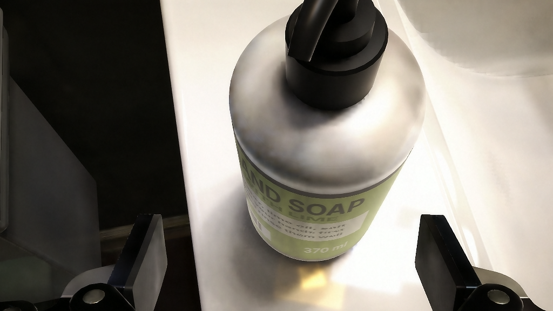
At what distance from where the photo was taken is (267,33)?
6.88 inches

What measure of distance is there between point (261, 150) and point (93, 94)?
54.0 cm

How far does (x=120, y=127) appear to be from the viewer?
28.96 inches

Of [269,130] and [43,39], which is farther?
[43,39]

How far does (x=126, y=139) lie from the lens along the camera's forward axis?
770 mm

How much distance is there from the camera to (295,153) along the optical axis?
15.8cm

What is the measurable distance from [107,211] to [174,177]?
19.1 cm

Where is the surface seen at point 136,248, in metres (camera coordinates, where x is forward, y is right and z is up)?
(0.152, -0.041, -0.027)

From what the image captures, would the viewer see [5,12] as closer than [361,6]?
No

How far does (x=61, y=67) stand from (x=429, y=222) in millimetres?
531

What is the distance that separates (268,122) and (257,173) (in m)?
0.026

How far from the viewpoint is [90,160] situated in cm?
81.1

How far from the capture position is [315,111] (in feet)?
0.523

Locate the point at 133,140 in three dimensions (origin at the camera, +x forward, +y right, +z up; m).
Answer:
(0.775, -0.214, 0.023)

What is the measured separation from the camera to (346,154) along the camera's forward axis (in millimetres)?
157

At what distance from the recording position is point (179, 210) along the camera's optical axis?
109.0cm

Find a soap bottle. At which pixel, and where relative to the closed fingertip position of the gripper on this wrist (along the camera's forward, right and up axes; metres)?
(297,153), offset (-0.029, 0.001, 0.023)

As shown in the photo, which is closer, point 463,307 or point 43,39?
point 463,307
